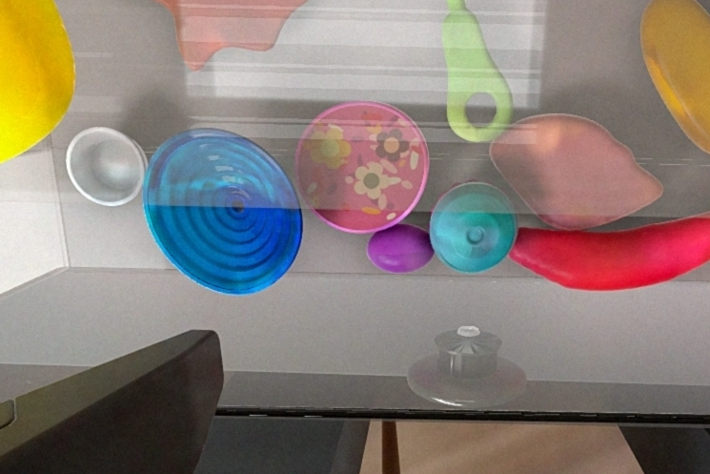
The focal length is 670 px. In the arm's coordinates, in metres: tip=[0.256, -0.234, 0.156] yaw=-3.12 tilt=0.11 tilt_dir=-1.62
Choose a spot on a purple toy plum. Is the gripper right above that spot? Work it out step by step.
Purple toy plum: pixel (409, 240)
Going straight down, the gripper lands at: (458, 229)
Gap right in the image ≈ -0.017 m
Gap up in the image ≈ -0.009 m
Image right, in the arm's axes = (cos(yaw), sin(yaw)) = (cos(-3.12), sin(-3.12)) = (-1.000, -0.022)
Image up, in the arm's axes = (-sin(yaw), cos(yaw)) = (0.022, -1.000)
Move = gap right × image right + gap up × image up = -0.017 × (-1.000, -0.022) + (-0.009) × (0.022, -1.000) = (0.017, 0.009) m
New position = tip + move = (0.256, -0.234) + (0.017, 0.009) = (0.273, -0.225) m
Distance to move = √(0.017² + 0.009²) = 0.019 m
Lined up (within 0.02 m)? 0.019 < 0.02, so yes
